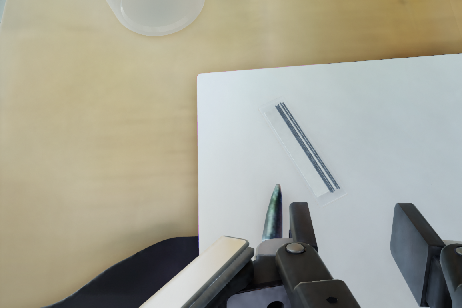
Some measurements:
<question>Do we move right or left to line up with the dark pen located at column 272, row 222?</question>
<answer>It's left for the dark pen located at column 272, row 222.</answer>
<question>In gripper-forward terms, how far away is the small clear rectangular strip located at column 311, row 161 from the tips? Measure in centimetres.</question>
<answer>5.9 cm.</answer>
<question>The spot at column 161, row 279: offset from the fingertips, in the hand frame? Measure in centimetres.</question>
<answer>Approximately 8.5 cm to the left, 4.7 cm down and 3.1 cm forward.</answer>
<question>Across and up/down, how far is the small clear rectangular strip located at column 311, row 161 from where the TCP is pointing? Measure in centimetres.</question>
<answer>Move 1.0 cm to the left and 0.7 cm up to align with the small clear rectangular strip located at column 311, row 161.</answer>
<question>Determine the left-right offset of the spot at column 382, row 243 from the fingertips. Measure in centimetres.</question>
<answer>About 2.3 cm to the right.</answer>
<question>If I'm looking through this camera, how far away is the dark pen located at column 272, row 222? Measure in centimetres.</question>
<answer>Depth: 20.4 cm.</answer>
<question>Quick one: depth of the spot at column 382, row 243? Measure in centimetres.</question>
<answer>Maybe 20.7 cm.</answer>
